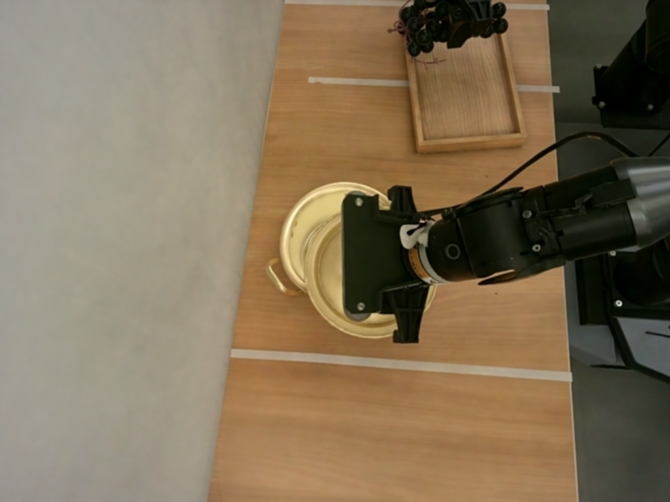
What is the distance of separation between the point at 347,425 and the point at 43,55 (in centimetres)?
50.7

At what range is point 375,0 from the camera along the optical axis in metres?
0.793

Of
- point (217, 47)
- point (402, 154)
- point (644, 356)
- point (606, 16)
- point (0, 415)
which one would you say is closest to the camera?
point (0, 415)

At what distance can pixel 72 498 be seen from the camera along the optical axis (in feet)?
0.968

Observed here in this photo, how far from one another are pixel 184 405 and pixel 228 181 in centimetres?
26.3

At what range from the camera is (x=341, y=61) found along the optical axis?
758mm

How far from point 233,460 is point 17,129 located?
1.589 feet

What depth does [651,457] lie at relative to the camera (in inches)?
47.91

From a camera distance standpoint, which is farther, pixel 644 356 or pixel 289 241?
pixel 644 356

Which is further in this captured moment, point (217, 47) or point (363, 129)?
point (363, 129)

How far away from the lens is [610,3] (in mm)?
1074

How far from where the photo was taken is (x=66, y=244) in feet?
0.888

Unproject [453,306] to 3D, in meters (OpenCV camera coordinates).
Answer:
(0.162, 0.076, 0.627)

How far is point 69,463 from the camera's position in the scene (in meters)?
0.288

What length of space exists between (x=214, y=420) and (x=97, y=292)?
0.327m

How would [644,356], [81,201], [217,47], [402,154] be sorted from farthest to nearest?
[644,356]
[402,154]
[217,47]
[81,201]

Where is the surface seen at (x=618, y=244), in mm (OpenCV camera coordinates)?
(182, -4, 293)

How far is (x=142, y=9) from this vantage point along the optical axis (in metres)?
0.336

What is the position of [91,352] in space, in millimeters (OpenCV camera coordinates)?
(-162, 68, 303)

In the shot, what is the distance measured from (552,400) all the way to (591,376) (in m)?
0.847

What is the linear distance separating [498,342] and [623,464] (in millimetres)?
934

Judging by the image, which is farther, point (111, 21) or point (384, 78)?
point (384, 78)

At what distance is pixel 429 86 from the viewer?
28.43 inches
